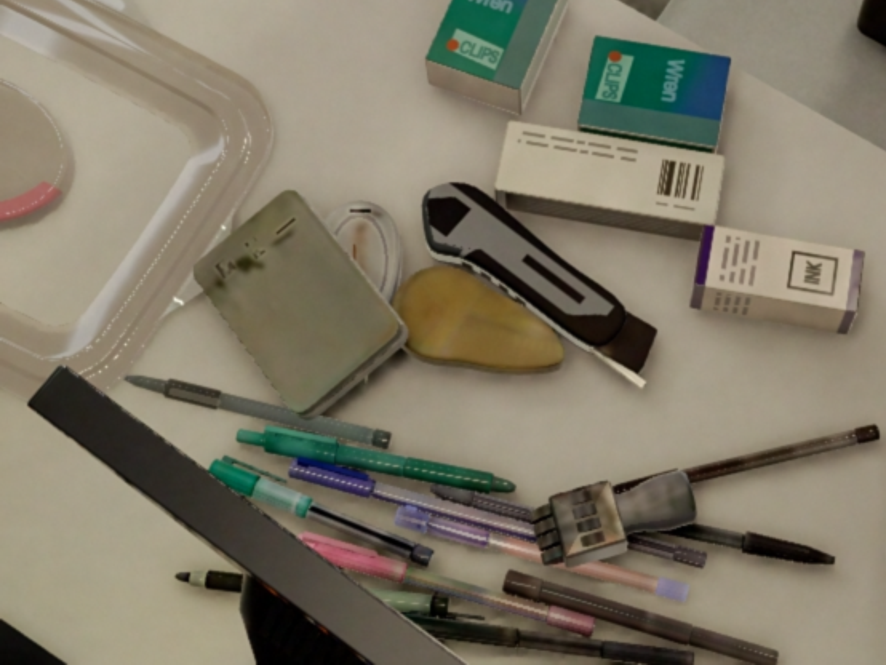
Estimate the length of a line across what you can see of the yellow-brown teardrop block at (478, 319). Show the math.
Physical size: about 4.4 cm
Opposite edges: (472, 369), (484, 284)
Size in the image = sqrt((484 - 472)^2 + (369 - 284)^2) = 86 px
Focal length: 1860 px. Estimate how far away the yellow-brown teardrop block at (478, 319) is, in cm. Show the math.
Distance from the camera = focal length * physical size / size in the image = 1860 * 4.4 / 86 = 95.2 cm
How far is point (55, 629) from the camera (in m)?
0.885
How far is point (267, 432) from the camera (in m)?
0.912
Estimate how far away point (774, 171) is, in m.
0.989
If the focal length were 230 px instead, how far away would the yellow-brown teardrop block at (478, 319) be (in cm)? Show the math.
Distance from the camera = focal length * physical size / size in the image = 230 * 4.4 / 86 = 11.8 cm
